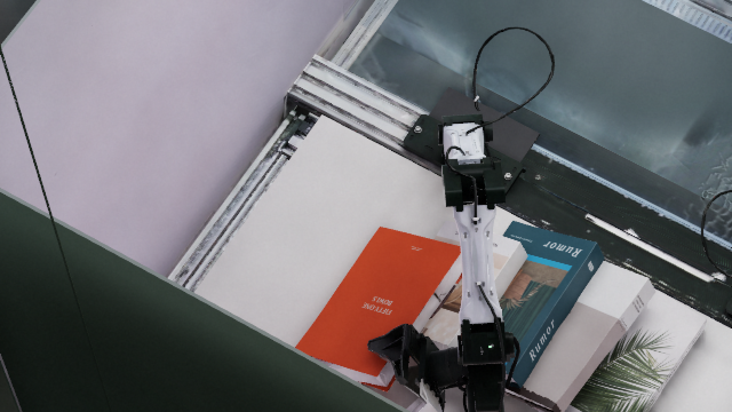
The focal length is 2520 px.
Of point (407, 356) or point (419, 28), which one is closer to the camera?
point (407, 356)

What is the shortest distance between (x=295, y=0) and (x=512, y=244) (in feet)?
1.77

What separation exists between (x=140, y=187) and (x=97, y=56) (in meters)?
0.41

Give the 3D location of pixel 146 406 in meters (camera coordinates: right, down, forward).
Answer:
(-0.309, 0.284, 3.558)

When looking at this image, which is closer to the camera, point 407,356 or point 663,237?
point 407,356

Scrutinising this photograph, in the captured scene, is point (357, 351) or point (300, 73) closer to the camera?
point (357, 351)

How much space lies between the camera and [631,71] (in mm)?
4309

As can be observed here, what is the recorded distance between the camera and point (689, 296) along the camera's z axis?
4099mm

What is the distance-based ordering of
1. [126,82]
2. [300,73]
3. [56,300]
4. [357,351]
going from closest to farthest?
[56,300] → [126,82] → [357,351] → [300,73]

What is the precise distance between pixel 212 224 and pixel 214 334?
109.6cm

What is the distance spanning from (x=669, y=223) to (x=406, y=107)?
494 mm

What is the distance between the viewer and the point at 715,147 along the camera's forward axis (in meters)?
4.23

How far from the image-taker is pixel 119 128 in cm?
374.1

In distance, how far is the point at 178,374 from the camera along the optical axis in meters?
3.37

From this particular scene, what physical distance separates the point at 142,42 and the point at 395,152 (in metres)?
0.73

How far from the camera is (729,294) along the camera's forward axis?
4099 mm

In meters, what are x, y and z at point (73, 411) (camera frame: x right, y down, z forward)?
(-0.437, 0.307, 3.768)

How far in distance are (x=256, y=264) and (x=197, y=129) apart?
271mm

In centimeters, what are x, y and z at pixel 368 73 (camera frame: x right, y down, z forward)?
(0.5, -22.7, 432.7)

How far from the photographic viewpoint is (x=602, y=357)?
3967 mm

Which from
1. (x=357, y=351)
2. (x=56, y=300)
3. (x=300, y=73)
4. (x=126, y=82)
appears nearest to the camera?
(x=56, y=300)

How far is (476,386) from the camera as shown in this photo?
3834 millimetres

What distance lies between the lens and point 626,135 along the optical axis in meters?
4.25
